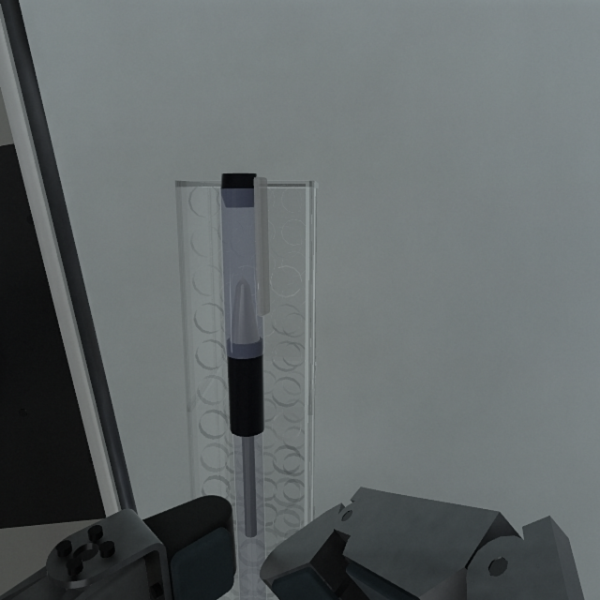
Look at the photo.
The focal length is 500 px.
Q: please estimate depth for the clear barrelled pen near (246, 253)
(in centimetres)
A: I'd say 13.4 centimetres.
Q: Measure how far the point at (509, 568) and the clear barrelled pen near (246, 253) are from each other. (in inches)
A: About 3.6 inches.
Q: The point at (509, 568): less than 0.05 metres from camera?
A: No
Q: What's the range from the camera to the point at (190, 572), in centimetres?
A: Roughly 13.7 centimetres.
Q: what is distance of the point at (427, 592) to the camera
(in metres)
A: Somewhere near 0.094 metres.
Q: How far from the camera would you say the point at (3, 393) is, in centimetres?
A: 73.6 centimetres from the camera.
